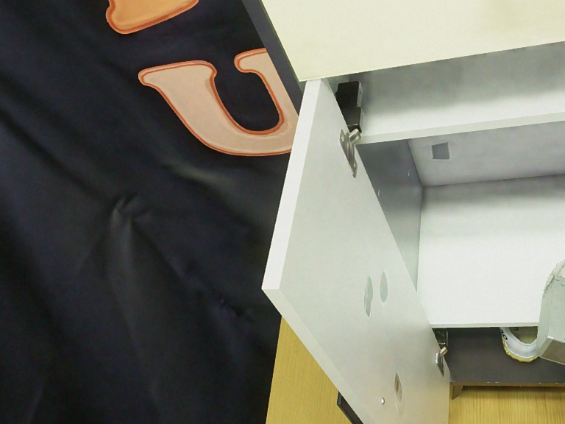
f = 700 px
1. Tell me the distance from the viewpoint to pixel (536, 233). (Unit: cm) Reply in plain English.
It's roughly 114 centimeters from the lens.
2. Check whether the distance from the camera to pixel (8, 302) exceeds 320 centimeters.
no
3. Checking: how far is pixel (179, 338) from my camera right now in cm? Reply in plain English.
The camera is 180 centimeters from pixel (179, 338).
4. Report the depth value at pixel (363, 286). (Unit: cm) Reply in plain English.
About 78 centimeters from the camera.
